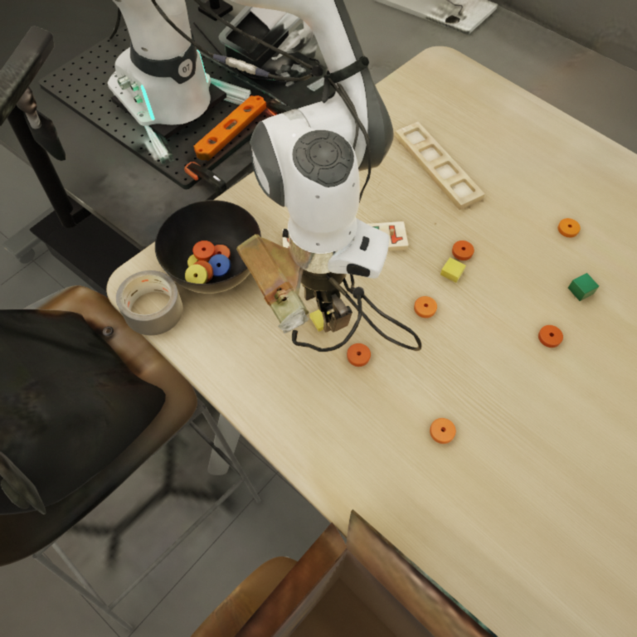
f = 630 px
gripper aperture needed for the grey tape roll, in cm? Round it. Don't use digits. nine centimetres
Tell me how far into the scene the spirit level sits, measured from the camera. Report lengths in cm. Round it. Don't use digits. one hundred twenty-five centimetres
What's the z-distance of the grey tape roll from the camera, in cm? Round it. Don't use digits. ninety-seven centimetres
